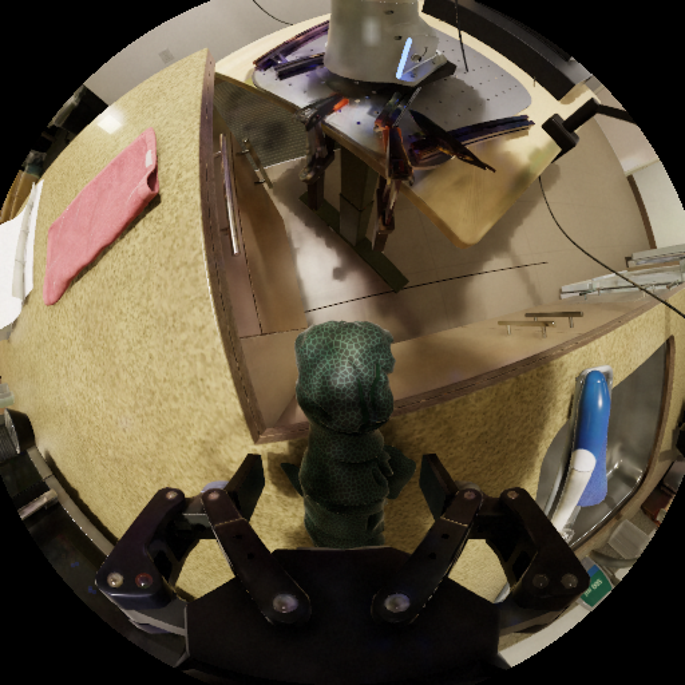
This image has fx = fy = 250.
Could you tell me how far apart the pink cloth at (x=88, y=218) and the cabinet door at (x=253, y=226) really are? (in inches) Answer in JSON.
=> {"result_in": 12.5}
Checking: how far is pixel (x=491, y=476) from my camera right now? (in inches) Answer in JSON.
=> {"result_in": 8.1}
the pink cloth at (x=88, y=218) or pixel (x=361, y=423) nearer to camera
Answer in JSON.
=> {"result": "pixel (x=361, y=423)"}
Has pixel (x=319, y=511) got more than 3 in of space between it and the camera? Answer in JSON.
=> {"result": true}
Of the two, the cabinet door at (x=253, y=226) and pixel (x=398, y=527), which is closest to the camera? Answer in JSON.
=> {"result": "pixel (x=398, y=527)"}
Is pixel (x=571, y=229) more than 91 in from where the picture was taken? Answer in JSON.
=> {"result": false}
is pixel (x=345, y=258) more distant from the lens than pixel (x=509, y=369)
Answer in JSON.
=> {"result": true}
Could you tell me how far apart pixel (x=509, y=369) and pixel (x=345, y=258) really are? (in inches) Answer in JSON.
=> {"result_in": 35.8}
